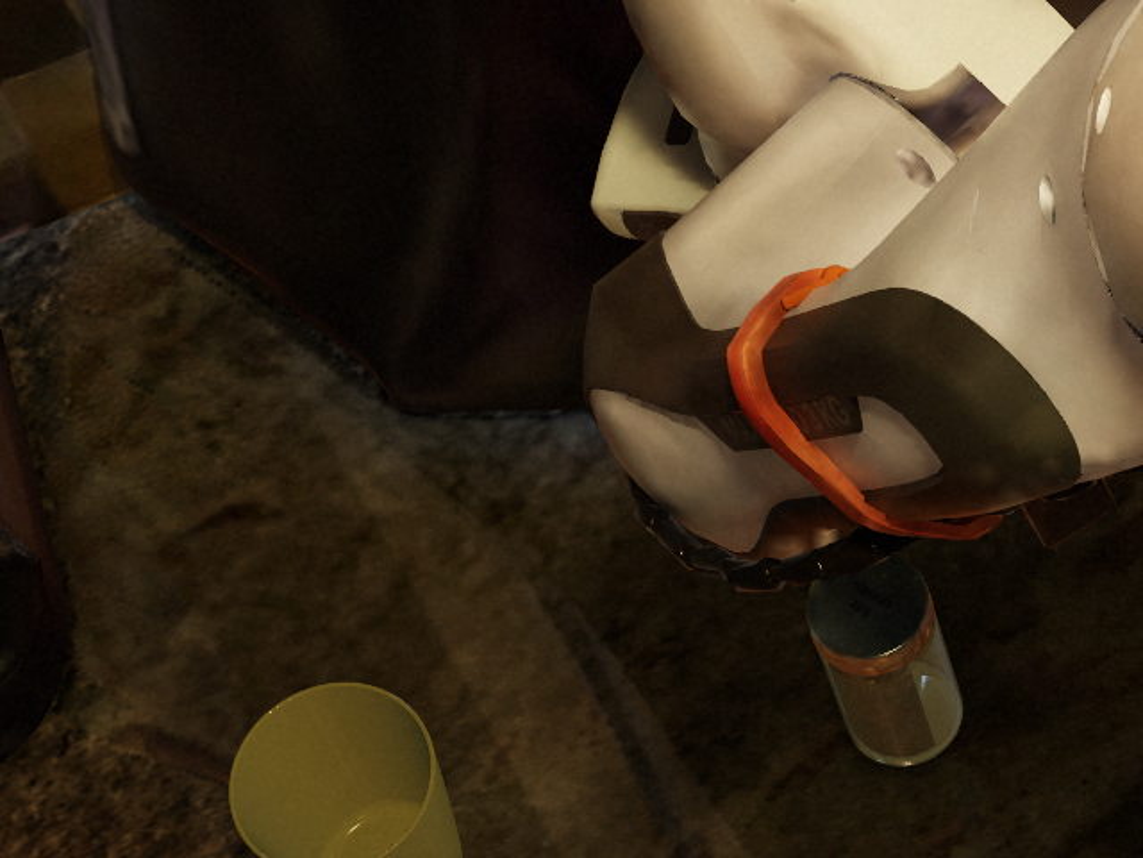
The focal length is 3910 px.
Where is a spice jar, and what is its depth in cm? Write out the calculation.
Pixel: (901, 701)
Opposite edges: (843, 717), (955, 677)
Size in the image = sqrt((955 - 843)^2 + (717 - 677)^2) = 119 px
Physical size ≈ 4.3 cm
Distance from the camera = focal length * physical size / size in the image = 3910 * 4.3 / 119 = 141.3 cm
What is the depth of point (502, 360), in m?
1.549
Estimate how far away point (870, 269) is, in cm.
90.3
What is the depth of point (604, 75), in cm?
147.8
